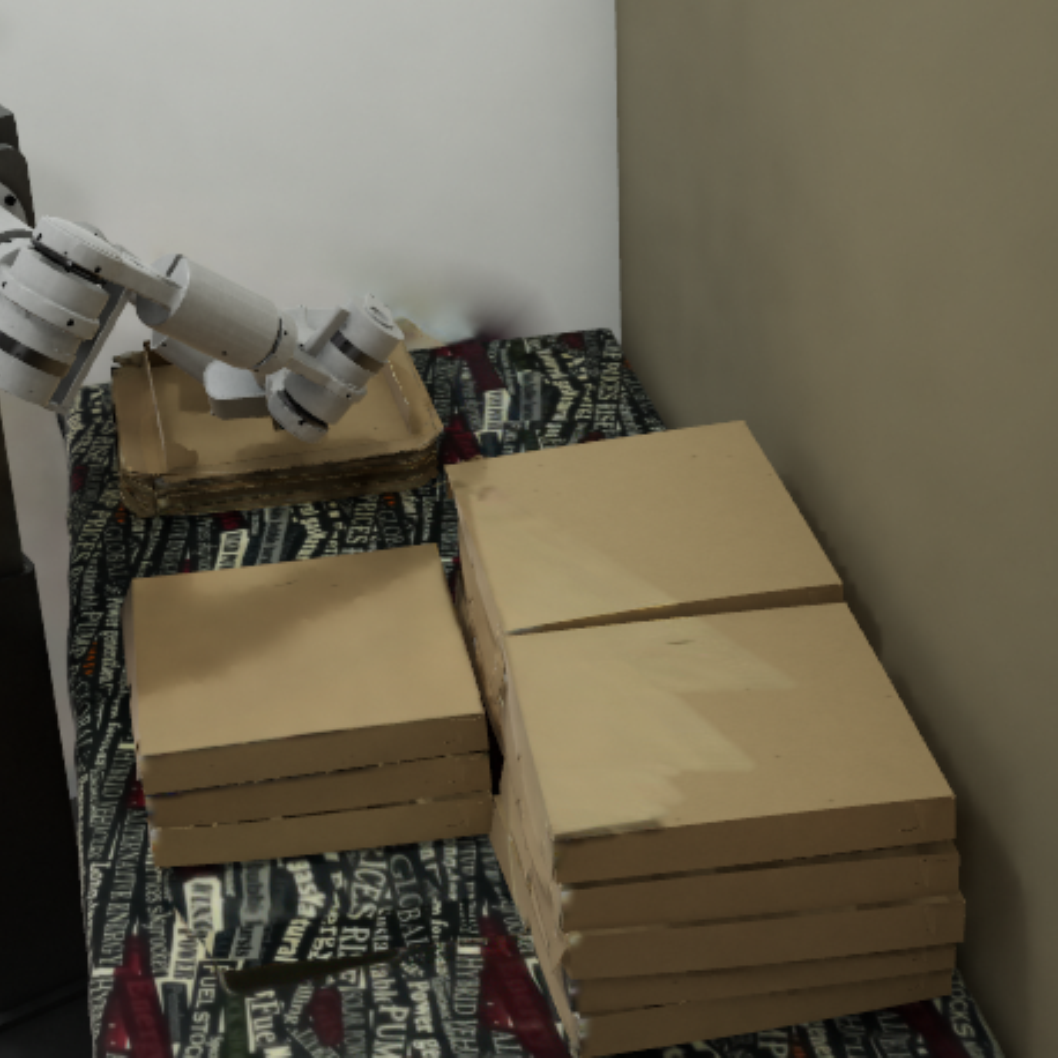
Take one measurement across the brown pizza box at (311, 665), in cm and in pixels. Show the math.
Physical span ~ 32.7 cm
Edges: (127, 688), (466, 647)
Apparent span = sqrt((466 - 127)**2 + (688 - 647)**2) = 341 px
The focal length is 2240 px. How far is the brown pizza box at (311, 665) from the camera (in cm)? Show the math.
Depth = focal length * physical span / apparent span = 2240 * 32.7 / 341 = 214.8 cm
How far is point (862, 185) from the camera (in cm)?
200.4
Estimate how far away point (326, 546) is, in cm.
264.7
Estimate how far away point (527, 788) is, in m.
1.87
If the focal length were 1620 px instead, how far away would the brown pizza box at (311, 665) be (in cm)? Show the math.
Depth = focal length * physical span / apparent span = 1620 * 32.7 / 341 = 155.3 cm
